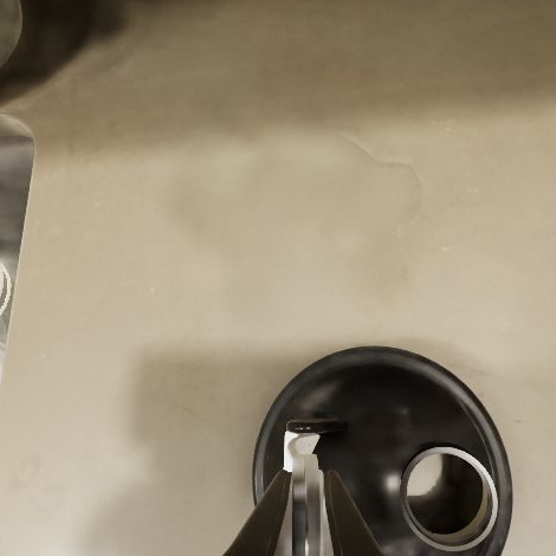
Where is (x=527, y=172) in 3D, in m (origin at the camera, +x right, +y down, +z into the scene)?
(0.125, -0.053, 0.242)

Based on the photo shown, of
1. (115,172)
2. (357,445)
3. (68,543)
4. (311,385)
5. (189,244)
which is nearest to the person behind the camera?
(357,445)

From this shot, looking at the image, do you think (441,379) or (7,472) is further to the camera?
(7,472)

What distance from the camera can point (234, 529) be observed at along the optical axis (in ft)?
0.692

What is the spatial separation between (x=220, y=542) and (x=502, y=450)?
0.116m

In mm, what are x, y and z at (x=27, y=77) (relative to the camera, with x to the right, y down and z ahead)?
(-150, -121, 309)

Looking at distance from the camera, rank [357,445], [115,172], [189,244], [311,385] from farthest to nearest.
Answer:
[115,172] > [189,244] > [311,385] > [357,445]

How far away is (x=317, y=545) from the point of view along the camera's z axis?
0.360 ft

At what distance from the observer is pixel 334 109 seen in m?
0.271

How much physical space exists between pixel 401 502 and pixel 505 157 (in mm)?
176

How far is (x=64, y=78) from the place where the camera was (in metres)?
0.305

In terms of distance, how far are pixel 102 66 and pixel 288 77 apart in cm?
11.4

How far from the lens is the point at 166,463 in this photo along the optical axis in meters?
0.224

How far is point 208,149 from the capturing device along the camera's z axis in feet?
0.898

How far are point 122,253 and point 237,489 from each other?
125mm

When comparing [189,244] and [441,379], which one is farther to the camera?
[189,244]

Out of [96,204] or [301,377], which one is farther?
[96,204]

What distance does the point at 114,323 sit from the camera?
248 millimetres

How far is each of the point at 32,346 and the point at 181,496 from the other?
0.102m

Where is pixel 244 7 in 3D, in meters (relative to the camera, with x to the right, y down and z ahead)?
(-0.021, -0.167, 0.305)

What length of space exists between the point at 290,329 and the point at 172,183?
4.04 inches

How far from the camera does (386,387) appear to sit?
181 millimetres

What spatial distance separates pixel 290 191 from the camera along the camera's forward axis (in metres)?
0.258
